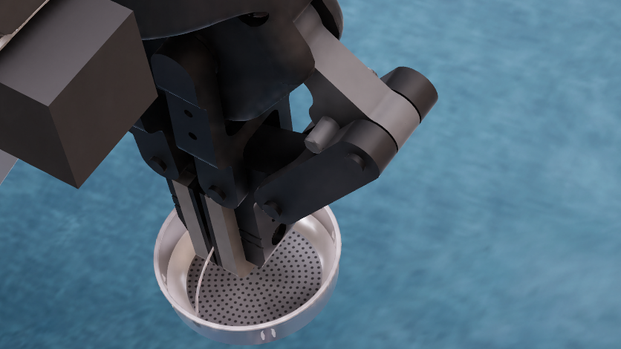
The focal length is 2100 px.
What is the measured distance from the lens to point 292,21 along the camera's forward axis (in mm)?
448

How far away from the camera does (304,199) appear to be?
491 mm

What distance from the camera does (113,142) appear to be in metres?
0.393

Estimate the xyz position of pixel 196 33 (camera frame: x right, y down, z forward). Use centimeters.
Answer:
(-2.5, -3.1, 46.3)

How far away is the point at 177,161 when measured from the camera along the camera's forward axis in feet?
1.705

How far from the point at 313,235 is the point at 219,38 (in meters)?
0.131

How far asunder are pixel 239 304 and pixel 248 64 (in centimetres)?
12.6

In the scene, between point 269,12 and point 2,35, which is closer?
point 2,35

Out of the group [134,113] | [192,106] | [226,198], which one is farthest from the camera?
[226,198]

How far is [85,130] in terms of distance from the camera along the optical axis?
383 millimetres

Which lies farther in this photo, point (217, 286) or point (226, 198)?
point (217, 286)

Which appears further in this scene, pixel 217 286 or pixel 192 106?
pixel 217 286

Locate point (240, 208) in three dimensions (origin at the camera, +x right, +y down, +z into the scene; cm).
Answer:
(-1.8, 0.9, 52.8)

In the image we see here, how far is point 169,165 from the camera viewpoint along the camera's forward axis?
0.521 m

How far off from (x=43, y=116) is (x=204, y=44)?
0.095 meters

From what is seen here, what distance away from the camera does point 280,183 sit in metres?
0.492

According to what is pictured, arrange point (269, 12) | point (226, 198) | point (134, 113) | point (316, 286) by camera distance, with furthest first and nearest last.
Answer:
point (316, 286), point (226, 198), point (269, 12), point (134, 113)

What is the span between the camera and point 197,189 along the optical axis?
1.736 ft

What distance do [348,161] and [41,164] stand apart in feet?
0.301

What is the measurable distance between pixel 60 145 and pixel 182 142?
118 mm

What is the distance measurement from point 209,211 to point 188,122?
0.165 ft

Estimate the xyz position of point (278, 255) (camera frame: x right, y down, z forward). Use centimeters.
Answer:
(-0.9, 2.2, 57.9)

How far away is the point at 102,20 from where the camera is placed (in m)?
0.379
